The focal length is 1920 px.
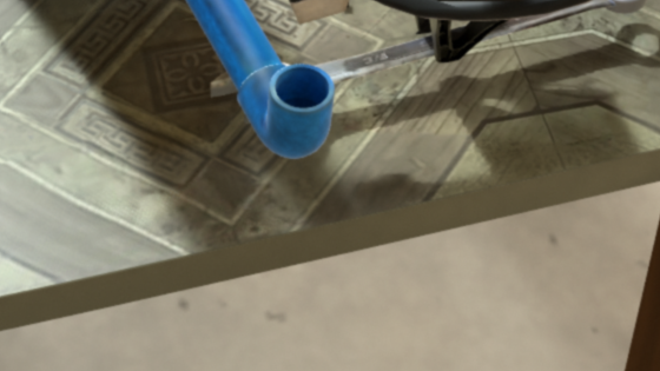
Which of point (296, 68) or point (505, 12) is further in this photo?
point (505, 12)

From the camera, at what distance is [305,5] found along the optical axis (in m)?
0.937

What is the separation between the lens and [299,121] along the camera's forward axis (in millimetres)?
734

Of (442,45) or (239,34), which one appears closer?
(239,34)

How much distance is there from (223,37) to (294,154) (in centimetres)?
6.4

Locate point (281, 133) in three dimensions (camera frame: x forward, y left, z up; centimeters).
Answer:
(74.3, 1.9, 2.0)

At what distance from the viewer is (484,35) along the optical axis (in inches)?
39.85

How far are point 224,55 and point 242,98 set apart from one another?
0.074ft

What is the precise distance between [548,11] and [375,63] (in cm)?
21.7

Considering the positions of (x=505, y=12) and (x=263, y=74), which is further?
(x=505, y=12)

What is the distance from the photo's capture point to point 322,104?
2.406 feet

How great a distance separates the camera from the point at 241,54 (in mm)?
775

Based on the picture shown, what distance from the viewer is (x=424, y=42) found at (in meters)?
1.029

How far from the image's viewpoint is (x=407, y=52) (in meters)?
1.025

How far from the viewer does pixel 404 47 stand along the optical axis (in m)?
1.027

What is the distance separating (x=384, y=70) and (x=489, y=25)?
6.2 centimetres

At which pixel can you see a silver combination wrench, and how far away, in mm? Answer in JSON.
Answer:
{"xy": [350, 67], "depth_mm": 1019}

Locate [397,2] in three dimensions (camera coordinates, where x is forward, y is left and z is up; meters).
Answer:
(0.850, -0.030, 0.081)
